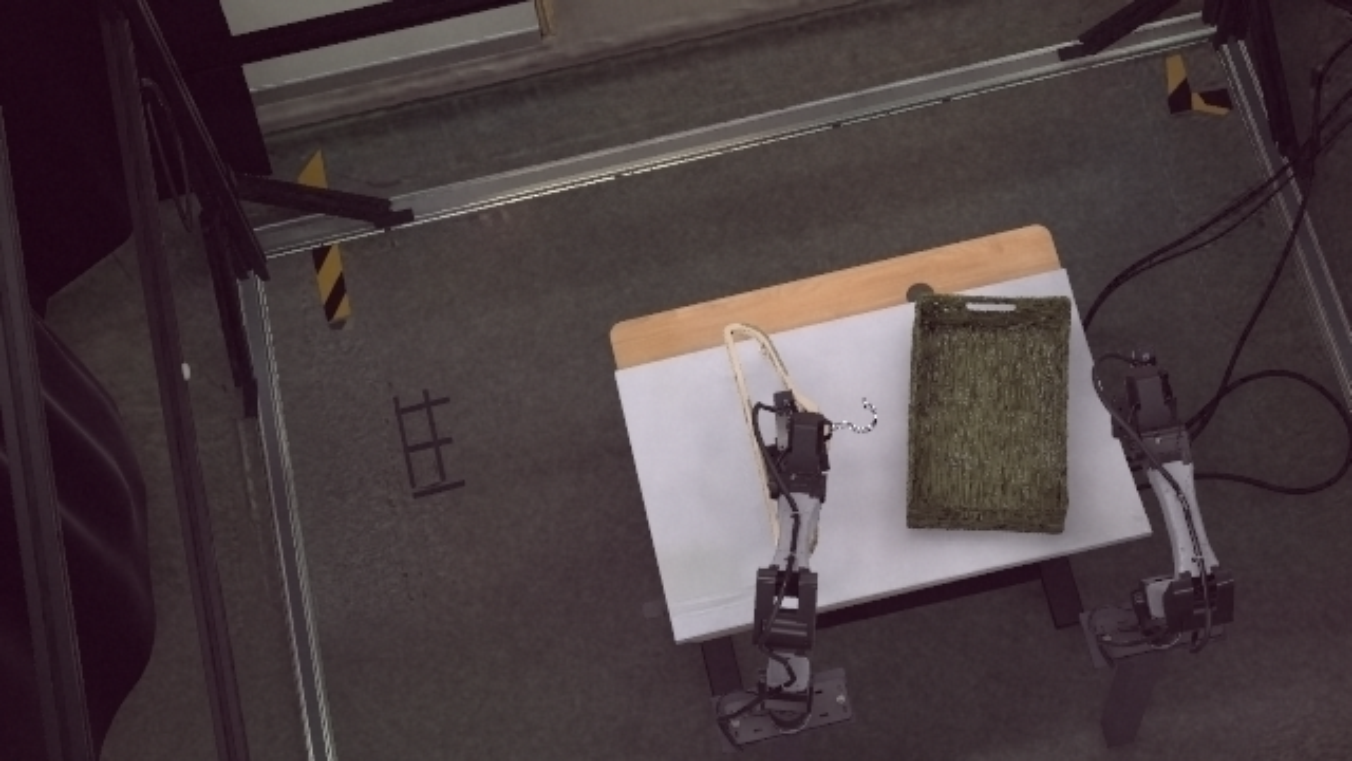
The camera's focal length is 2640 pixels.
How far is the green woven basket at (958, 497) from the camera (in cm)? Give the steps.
Actual size ≈ 40.2 cm
Opposite edges: (986, 530), (992, 296)
Size in the image = √((992 − 986)² + (530 − 296)²) = 234 px
Depth = focal length × actual size ÷ size in the image = 2640 × 40.2 ÷ 234 = 453.5 cm
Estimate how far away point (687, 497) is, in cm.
446.2
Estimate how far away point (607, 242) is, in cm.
536.7
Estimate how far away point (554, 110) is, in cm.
548.6
